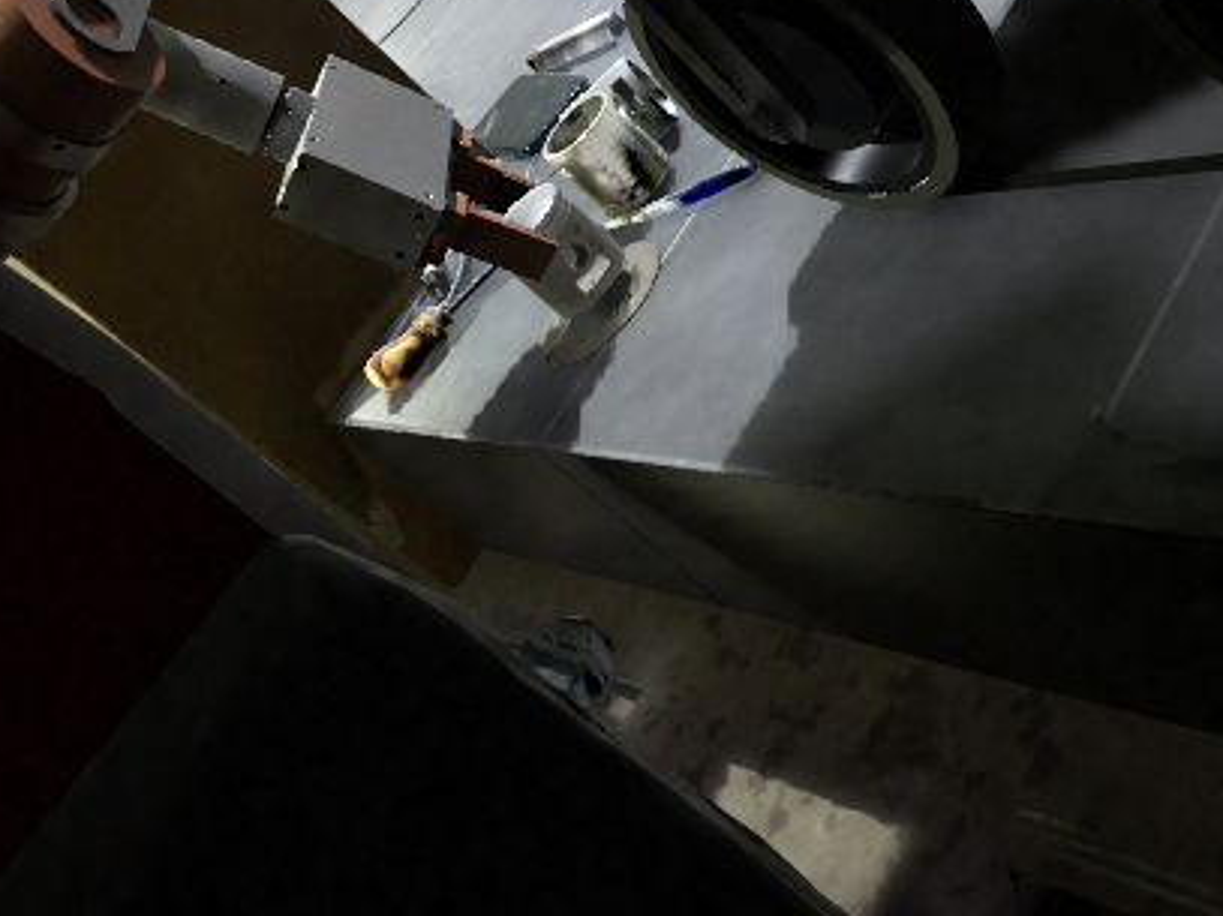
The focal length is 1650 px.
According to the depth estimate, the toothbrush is 1.031 metres from the camera.
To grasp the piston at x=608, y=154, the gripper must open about 0.054 metres.
